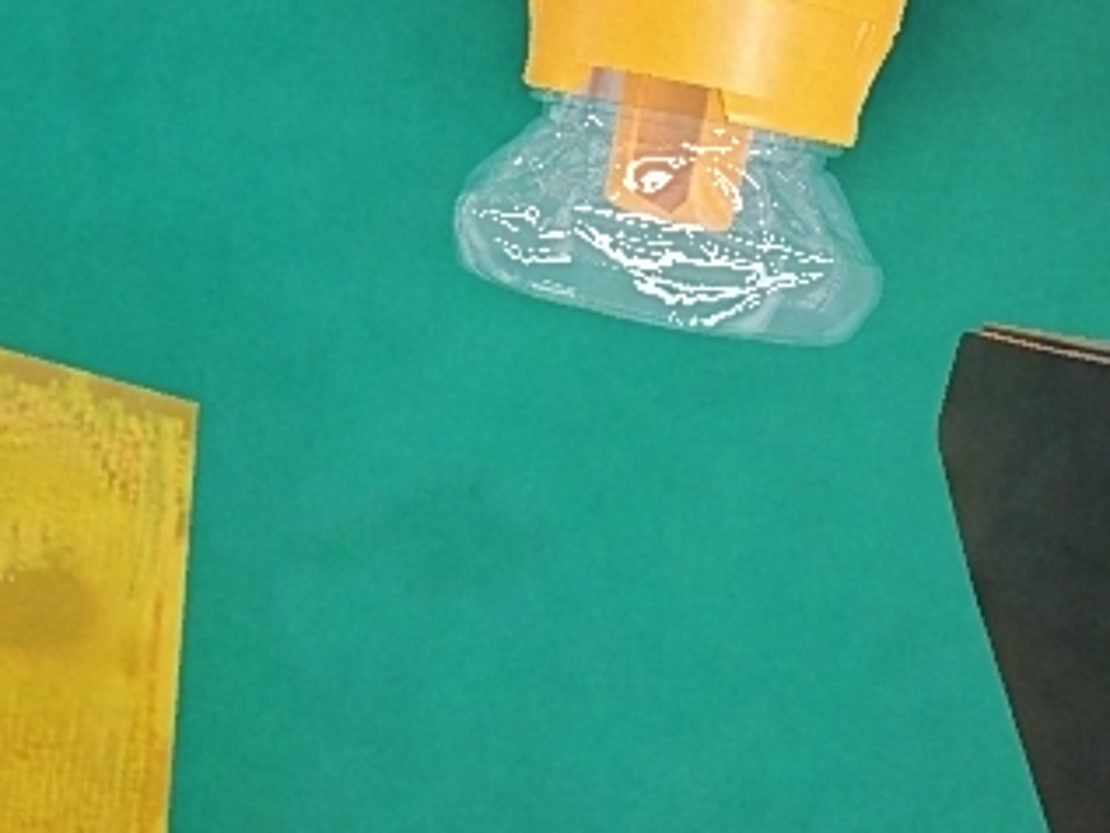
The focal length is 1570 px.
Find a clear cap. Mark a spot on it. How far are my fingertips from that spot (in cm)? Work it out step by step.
Where the fingertips would meet: pixel (446, 375), depth ≈ 11.7 cm
Clear cap: pixel (600, 225), depth ≈ 20.5 cm
Forward = object depth - fingertip depth = 20.5 - 11.7 = 8.8 cm
Right of the fingertips ≈ 1.5 cm
Down from the fingertips ≈ -1.3 cm
Total distance = sqrt(forward^2 + right^2 + down^2) = sqrt(8.8^2 + 1.5^2 + (-1.3)^2) = 9.0 cm
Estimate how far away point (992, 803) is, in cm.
25.4
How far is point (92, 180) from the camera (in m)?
0.313
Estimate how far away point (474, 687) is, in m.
0.286
